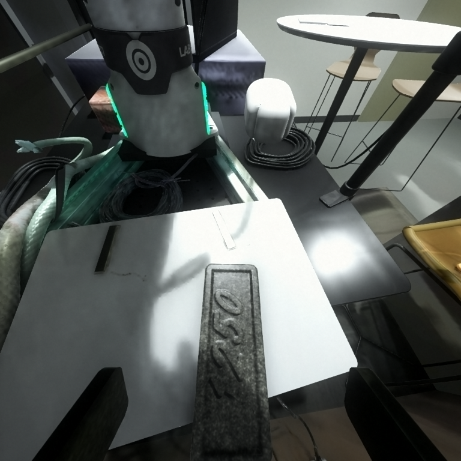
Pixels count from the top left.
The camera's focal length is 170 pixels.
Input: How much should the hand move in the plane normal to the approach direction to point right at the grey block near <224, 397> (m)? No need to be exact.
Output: Left 0.01 m, down 0.06 m
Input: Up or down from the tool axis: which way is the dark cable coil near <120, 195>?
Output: Up
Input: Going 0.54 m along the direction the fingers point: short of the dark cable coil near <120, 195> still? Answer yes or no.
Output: No
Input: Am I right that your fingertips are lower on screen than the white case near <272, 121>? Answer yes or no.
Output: Yes
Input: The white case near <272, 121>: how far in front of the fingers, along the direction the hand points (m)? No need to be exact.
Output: 0.32 m
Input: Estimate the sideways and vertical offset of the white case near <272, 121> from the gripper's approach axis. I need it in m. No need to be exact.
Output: Right 0.09 m, up 0.23 m
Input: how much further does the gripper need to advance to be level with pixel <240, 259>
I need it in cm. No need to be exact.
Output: 12 cm
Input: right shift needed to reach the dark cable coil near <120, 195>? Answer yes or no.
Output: No
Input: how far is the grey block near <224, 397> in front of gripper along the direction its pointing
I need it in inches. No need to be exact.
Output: 1 in
